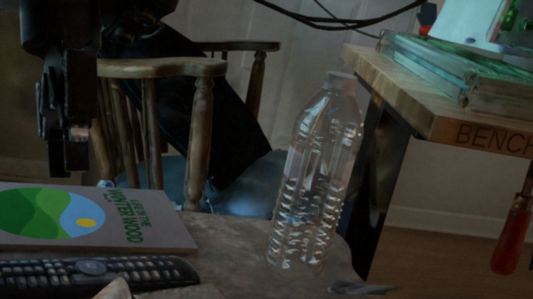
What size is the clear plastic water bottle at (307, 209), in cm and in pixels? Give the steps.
Real span ≈ 18.1 cm
Edges: (290, 280), (337, 94)
Span in the image = √((337 − 290)² + (280 − 94)²) = 192 px
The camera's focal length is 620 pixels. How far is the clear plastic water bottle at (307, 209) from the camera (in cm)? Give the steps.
Depth = focal length × real span / span in the image = 620 × 18.1 / 192 = 58.4 cm
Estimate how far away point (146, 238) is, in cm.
63.1
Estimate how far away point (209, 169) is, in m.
1.027
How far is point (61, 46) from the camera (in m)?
0.559
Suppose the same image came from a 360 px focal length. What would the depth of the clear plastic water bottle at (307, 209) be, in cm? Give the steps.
Depth = focal length × real span / span in the image = 360 × 18.1 / 192 = 33.9 cm
